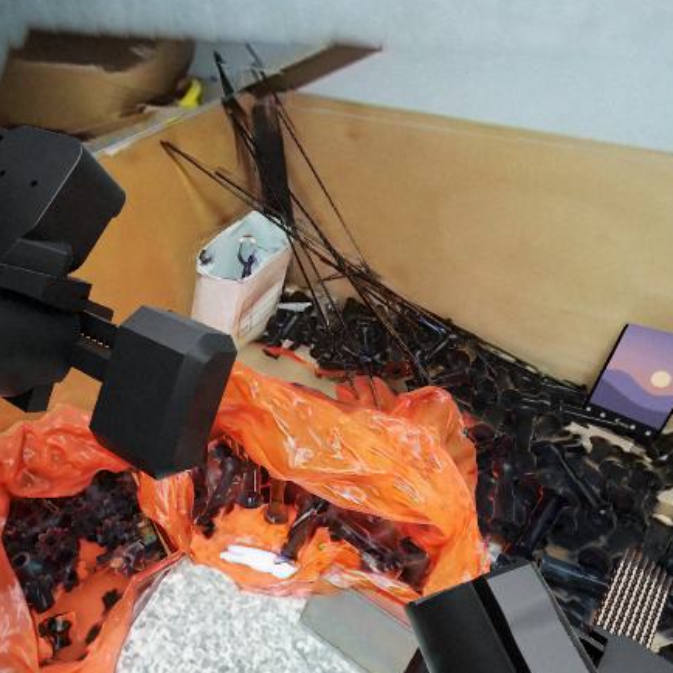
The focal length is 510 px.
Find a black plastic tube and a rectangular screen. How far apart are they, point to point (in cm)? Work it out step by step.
Black plastic tube: at (628, 496), depth ≈ 48.1 cm
Rectangular screen: at (622, 386), depth ≈ 57.5 cm
Gap in the image plane ≈ 11.1 cm
Depth gap = 57.5 − 48.1 = 9.4 cm
Distance = √(gap in the image plane² + depth gap²) = √(11.1² + 9.4²) = 14.5 cm
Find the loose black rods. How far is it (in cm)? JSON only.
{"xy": [345, 270], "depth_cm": 59.3}
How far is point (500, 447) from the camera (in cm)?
53.1
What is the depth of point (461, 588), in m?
0.190
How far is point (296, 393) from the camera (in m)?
0.436
